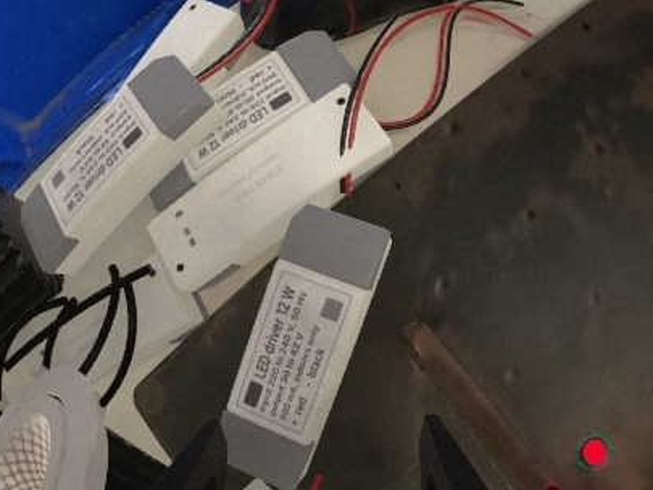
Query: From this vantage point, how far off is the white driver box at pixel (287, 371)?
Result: The white driver box at pixel (287, 371) sits about 13.3 cm away.
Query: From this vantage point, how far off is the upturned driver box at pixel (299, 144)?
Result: The upturned driver box at pixel (299, 144) sits about 15.3 cm away.
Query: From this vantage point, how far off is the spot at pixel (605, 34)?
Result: The spot at pixel (605, 34) sits about 14.9 cm away.
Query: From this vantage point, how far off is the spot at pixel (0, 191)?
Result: The spot at pixel (0, 191) sits about 16.6 cm away.
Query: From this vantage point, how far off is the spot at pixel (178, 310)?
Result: The spot at pixel (178, 310) sits about 15.4 cm away.
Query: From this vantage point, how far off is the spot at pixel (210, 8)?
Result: The spot at pixel (210, 8) sits about 17.2 cm away.
